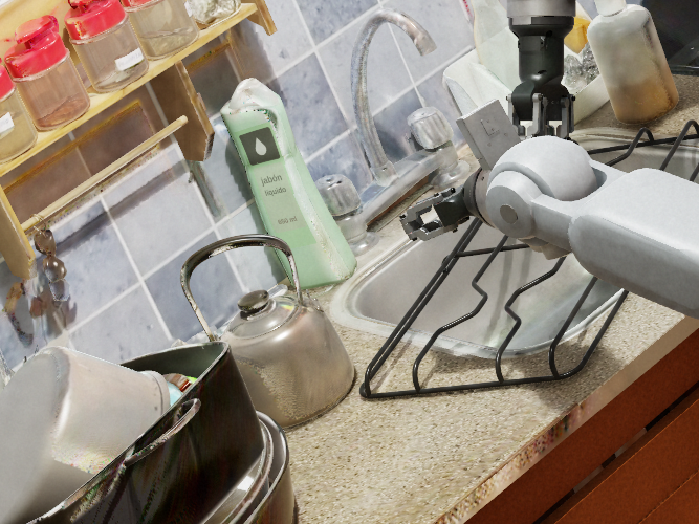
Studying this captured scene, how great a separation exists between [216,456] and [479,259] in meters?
0.68

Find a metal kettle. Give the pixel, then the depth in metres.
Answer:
(288, 390), 2.224 metres

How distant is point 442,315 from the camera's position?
2.56 m

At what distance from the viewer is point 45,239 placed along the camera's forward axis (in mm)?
2323

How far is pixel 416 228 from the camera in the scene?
213.7cm

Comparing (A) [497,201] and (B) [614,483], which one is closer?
(A) [497,201]

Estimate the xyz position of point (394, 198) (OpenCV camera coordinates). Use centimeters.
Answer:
(5.4, -7.6, 258.9)

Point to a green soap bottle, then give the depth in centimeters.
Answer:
[322,237], 247.7 centimeters

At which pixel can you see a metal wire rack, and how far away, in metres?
(477,222), 2.496 metres

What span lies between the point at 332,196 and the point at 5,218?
1.411 ft

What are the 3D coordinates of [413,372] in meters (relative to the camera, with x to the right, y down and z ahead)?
(0.065, 0.112, 2.191)

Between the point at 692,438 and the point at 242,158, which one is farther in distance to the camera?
the point at 242,158

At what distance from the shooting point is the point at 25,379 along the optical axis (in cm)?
208.8

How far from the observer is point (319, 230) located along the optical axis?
8.115 ft

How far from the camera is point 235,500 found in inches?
84.06

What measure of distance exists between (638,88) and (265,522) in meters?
0.83

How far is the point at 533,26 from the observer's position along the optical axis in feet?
7.52

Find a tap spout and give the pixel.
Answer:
(369, 133)

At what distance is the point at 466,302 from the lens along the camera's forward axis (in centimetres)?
257.9

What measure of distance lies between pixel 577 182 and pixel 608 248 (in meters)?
0.09

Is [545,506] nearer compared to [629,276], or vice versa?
[629,276]
